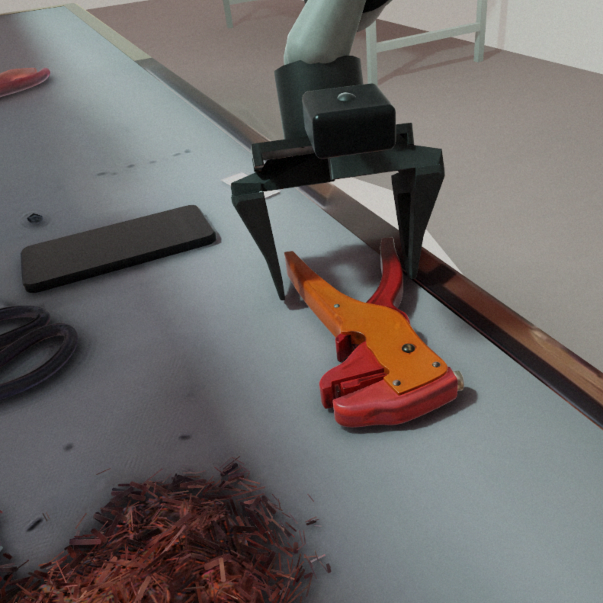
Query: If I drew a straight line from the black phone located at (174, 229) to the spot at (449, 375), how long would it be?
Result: approximately 0.291 m
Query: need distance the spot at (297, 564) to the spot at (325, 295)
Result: approximately 0.177 m
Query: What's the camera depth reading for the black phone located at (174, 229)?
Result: approximately 0.510 m
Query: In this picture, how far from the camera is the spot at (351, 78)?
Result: approximately 0.371 m
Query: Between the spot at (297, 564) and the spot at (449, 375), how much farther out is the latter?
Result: approximately 0.060 m
